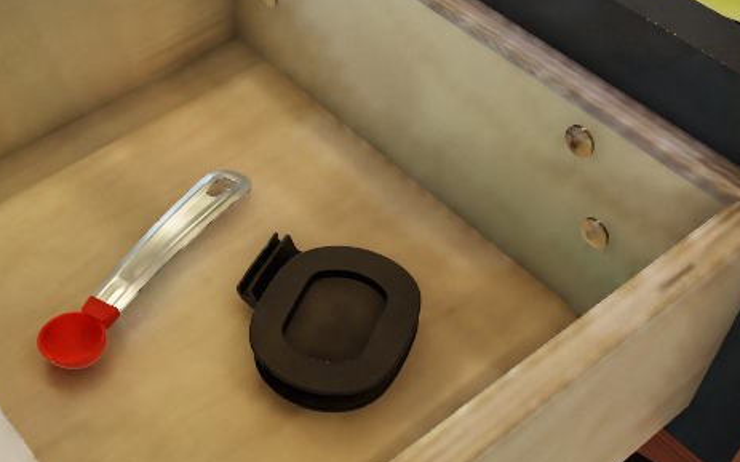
what's the real distance the black lid at (341, 338) to the measuring spoon at (59, 341)
(in cm) Number only.
10
Tell me if the measuring spoon at (59, 341) is beyond 20 centimetres from the camera. (yes/no)
Yes
From where this photo was taken, how far away is pixel (243, 384)? (in cm) Number only.
34
depth from camera for the black lid at (341, 338)
(in cm) Number only.
34
